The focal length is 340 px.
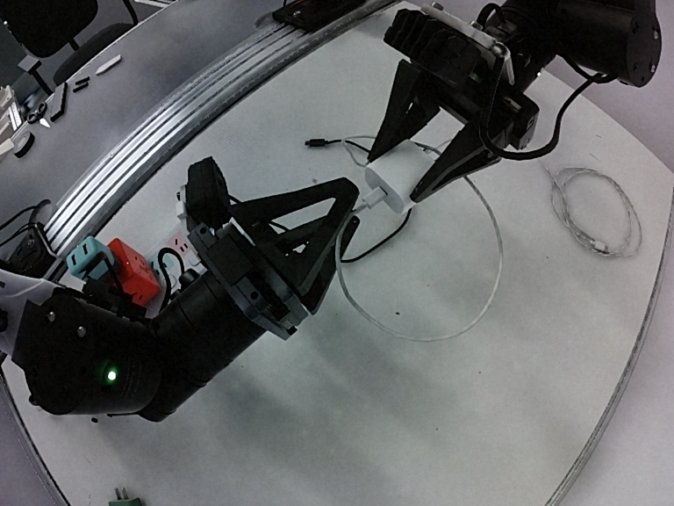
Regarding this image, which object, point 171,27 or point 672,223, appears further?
point 171,27

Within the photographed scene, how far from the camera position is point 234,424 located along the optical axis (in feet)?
1.094

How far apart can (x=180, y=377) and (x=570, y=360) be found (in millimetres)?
415

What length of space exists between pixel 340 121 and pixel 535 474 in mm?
539

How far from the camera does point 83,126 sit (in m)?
0.520

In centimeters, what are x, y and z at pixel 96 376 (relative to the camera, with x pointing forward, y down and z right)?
(11.1, 5.2, -10.1)

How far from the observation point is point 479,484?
0.292 meters

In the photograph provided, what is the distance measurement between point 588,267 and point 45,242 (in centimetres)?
80.5

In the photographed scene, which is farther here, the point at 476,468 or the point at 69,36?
the point at 69,36

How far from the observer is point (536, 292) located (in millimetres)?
370

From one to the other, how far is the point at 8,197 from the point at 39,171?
4.34 inches

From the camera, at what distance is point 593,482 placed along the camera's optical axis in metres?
0.256

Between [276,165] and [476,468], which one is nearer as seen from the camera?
[476,468]

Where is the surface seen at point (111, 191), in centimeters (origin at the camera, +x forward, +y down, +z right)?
(44.8, -9.7, -35.3)

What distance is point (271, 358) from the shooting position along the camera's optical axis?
0.360m

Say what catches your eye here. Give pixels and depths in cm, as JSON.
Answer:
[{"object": "long white cable", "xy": [423, 340], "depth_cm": 20.8}]

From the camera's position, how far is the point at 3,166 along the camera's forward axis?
1.703ft

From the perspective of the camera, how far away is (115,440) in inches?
12.75
